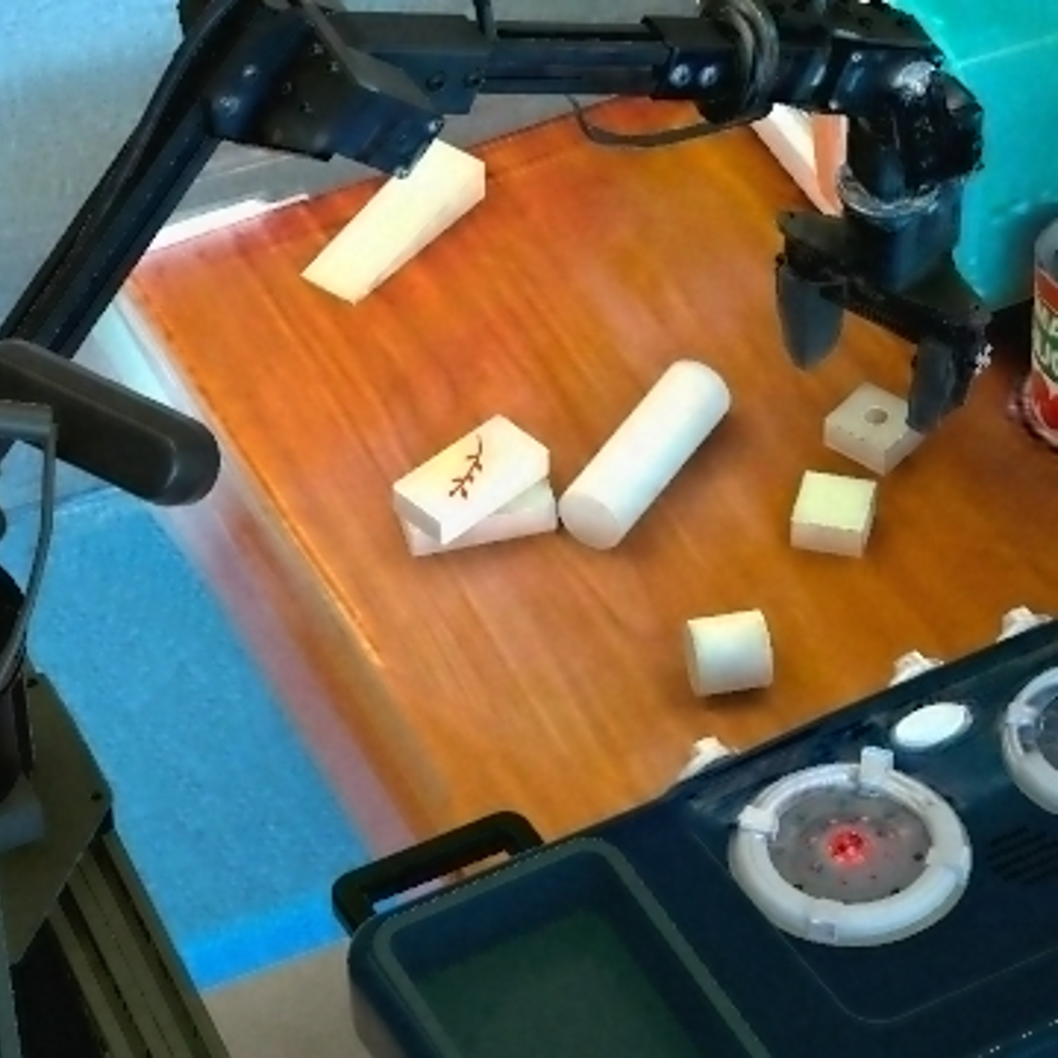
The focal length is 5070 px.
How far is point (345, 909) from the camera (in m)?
1.893
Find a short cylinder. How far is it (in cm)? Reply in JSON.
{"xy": [730, 636], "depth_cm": 198.2}
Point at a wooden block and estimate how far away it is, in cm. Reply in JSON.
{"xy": [480, 483], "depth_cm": 205.3}
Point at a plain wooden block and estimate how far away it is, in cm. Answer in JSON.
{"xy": [841, 509], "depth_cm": 204.6}
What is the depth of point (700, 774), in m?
1.914
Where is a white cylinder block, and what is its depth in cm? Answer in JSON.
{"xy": [618, 498], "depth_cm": 204.6}
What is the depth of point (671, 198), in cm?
221.2
